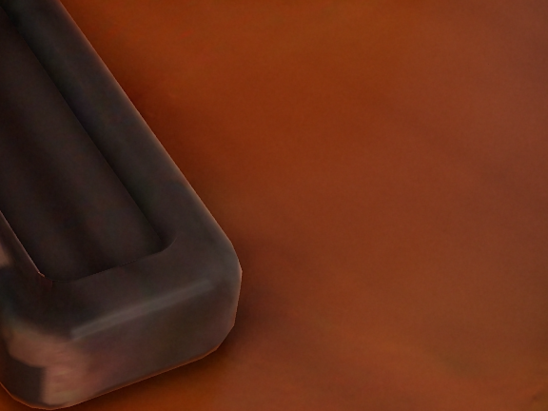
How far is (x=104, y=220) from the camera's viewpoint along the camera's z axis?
399 millimetres

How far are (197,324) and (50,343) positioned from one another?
0.104ft

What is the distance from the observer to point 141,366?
15.38 inches

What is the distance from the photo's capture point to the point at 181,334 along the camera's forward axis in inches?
15.35

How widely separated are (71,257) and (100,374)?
2.4cm

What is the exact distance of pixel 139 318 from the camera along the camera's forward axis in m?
0.381

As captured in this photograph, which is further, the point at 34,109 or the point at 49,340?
the point at 34,109

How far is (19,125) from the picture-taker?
415 mm

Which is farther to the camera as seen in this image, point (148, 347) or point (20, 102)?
point (20, 102)

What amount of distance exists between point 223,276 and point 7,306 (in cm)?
4.2

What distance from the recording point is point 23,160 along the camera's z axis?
408 millimetres

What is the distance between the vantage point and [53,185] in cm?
40.4

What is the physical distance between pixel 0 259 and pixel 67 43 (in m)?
0.063

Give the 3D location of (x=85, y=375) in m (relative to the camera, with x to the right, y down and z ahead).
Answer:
(-0.036, 0.032, 0.383)

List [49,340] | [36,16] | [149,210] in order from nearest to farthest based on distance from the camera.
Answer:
[49,340], [149,210], [36,16]

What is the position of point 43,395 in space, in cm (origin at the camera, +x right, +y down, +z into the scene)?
(-4.4, 3.6, 38.3)

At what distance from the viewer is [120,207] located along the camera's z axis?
40.2cm

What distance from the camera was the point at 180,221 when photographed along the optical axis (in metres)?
0.395

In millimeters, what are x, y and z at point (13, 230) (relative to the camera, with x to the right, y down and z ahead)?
(-51, 5, 394)

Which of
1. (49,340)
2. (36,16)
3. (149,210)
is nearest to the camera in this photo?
(49,340)

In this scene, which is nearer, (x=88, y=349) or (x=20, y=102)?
(x=88, y=349)

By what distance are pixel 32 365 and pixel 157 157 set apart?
5.4cm
